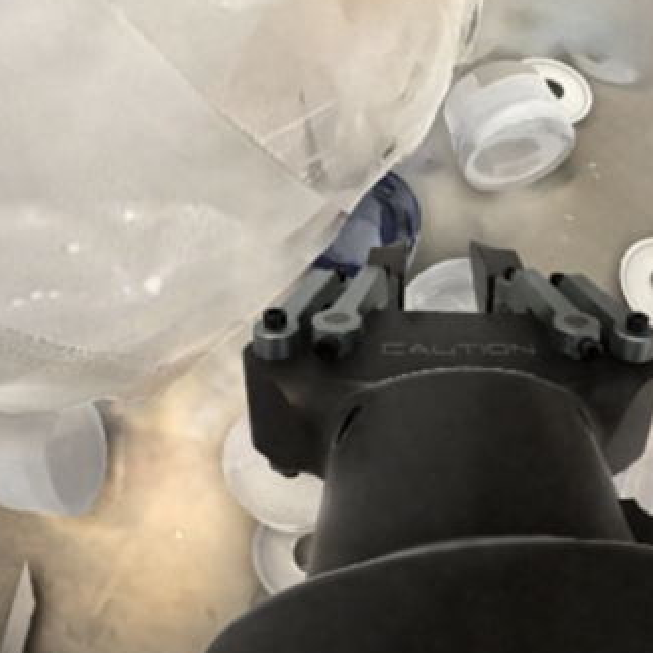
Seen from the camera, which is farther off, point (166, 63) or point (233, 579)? point (233, 579)
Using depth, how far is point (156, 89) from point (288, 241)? roughly 9.5 centimetres
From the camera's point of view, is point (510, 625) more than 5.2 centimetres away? no
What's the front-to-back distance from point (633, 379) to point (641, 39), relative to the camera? roughly 21.4 centimetres
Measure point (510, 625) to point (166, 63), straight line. roughly 13.5 centimetres
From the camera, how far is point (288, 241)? roughly 21.8 centimetres
